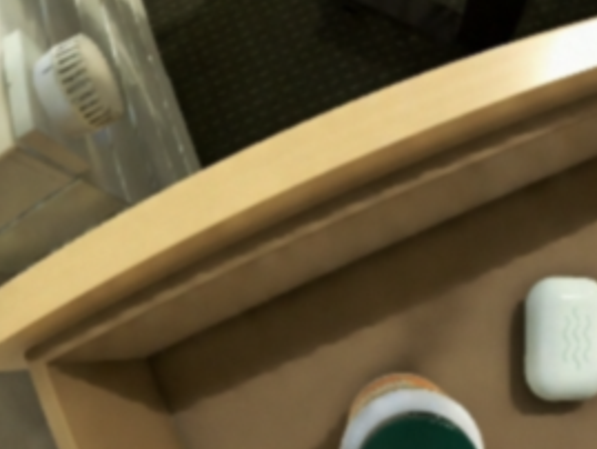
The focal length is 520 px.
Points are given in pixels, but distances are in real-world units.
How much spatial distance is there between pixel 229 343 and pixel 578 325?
17.2cm

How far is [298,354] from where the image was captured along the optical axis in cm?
25.0

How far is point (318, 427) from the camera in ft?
0.789

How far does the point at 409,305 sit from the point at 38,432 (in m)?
0.282

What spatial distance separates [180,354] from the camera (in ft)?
0.847

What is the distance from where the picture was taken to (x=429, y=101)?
15.1cm

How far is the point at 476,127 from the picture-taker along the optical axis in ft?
0.537

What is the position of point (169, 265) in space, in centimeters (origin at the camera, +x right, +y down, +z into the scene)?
(-4.3, 1.3, 16.9)

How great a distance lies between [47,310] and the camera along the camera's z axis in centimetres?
15.6

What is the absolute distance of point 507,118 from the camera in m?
0.166

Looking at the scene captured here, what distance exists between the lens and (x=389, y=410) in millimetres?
156

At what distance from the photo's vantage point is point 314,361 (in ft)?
0.813

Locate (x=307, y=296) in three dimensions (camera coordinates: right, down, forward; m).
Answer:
(0.004, 0.036, 0.255)

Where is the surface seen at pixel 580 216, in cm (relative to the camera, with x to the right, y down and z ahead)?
(14.7, -0.8, 24.4)
